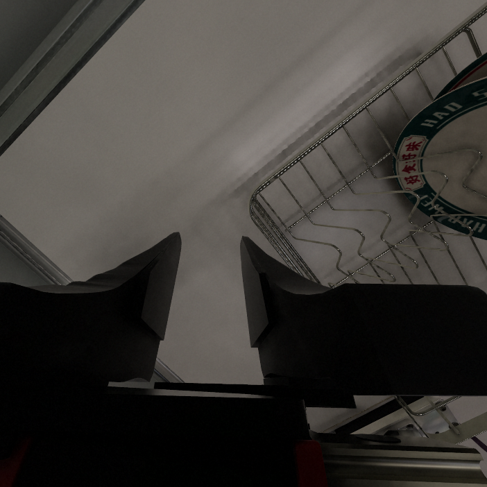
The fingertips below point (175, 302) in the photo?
No.
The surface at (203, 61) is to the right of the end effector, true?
No.
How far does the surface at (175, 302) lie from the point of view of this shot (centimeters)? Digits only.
34.3
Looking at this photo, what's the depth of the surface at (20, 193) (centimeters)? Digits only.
29.7
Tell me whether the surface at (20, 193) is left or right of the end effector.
left
